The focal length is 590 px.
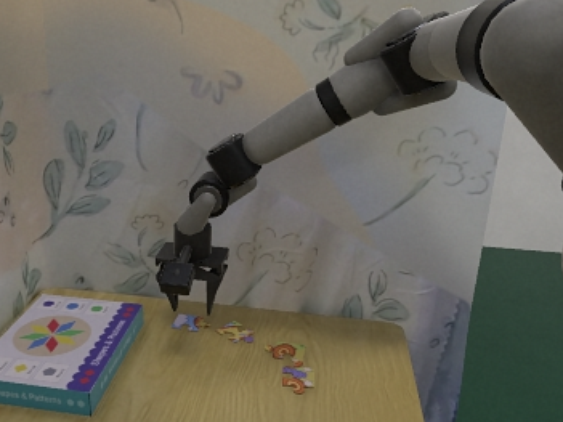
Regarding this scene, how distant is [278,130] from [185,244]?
0.718ft

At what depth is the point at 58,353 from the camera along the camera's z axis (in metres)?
0.752

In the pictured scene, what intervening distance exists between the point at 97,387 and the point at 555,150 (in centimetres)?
55.6

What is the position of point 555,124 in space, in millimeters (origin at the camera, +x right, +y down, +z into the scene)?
(195, -63, 459)

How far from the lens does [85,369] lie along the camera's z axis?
725mm

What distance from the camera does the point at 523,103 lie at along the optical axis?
46.1 centimetres

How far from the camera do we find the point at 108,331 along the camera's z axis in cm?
81.3

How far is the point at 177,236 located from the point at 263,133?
0.203 meters

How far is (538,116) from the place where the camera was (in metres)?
0.462

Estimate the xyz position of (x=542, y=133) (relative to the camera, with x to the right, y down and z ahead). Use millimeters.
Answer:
(193, -59, 474)

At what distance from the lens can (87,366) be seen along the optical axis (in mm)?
731

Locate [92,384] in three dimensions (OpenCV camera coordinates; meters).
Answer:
(-0.233, 0.210, 0.699)

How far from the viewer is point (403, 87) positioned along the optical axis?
2.348 ft

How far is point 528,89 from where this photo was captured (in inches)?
17.64

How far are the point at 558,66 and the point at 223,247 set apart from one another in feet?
1.909

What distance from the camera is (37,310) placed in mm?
851
